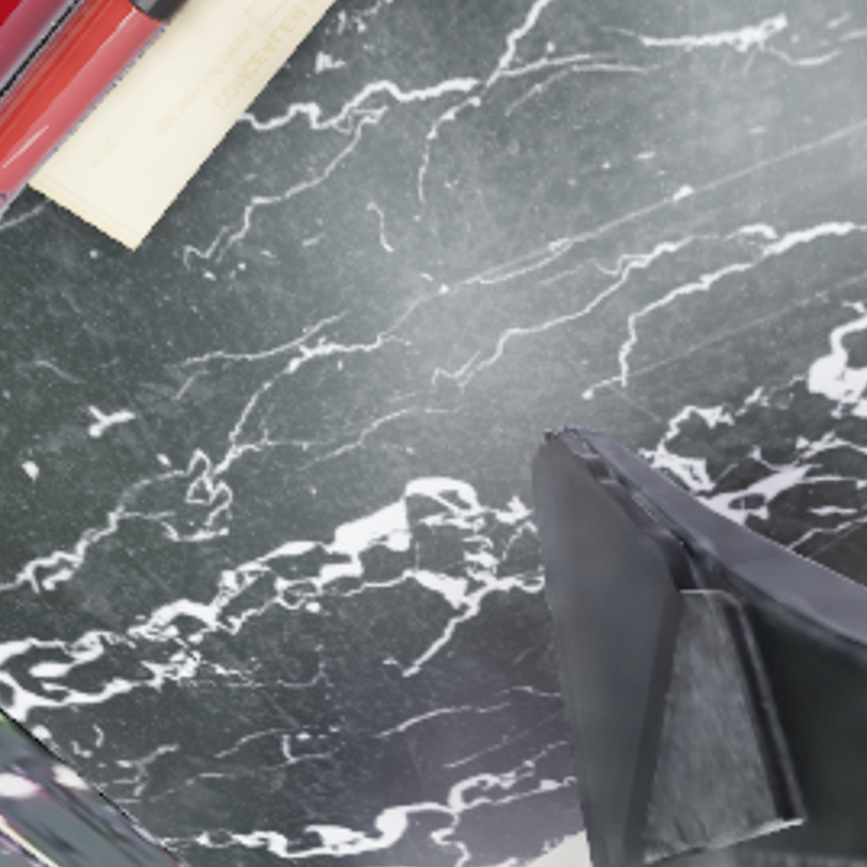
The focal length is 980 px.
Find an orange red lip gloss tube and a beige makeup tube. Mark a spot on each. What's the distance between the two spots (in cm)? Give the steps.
Orange red lip gloss tube: pixel (59, 104), depth ≈ 20.7 cm
Beige makeup tube: pixel (127, 159), depth ≈ 21.8 cm
Gap in the image plane ≈ 1.4 cm
Depth gap = 21.8 - 20.7 = 1.1 cm
Straight-line distance = sqrt(gap in the image plane^2 + depth gap^2) = sqrt(1.4^2 + 1.1^2) = 1.8 cm
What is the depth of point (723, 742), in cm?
8.5
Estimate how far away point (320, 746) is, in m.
0.37
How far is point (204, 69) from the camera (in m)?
0.20
